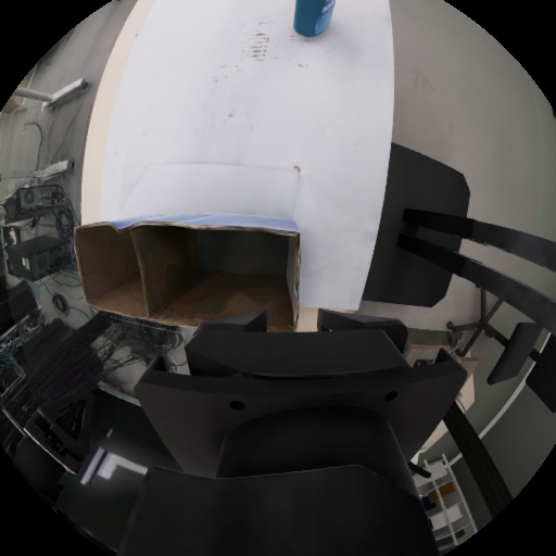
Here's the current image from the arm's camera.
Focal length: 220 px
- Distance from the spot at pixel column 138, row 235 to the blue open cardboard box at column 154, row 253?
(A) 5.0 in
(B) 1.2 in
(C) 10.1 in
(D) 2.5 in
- B
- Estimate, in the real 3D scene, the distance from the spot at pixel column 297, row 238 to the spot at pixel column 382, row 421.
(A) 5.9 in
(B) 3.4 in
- A
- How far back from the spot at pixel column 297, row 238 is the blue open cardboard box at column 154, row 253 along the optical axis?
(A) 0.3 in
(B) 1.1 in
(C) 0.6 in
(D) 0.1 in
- B
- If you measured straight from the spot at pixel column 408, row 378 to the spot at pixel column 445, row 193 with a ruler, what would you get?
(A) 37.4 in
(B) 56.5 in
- A
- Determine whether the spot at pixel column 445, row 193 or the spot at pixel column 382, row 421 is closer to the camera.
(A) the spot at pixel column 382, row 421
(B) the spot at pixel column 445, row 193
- A
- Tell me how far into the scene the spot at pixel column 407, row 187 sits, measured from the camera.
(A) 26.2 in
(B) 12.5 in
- A
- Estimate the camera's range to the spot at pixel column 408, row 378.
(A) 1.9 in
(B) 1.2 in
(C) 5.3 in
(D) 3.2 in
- A
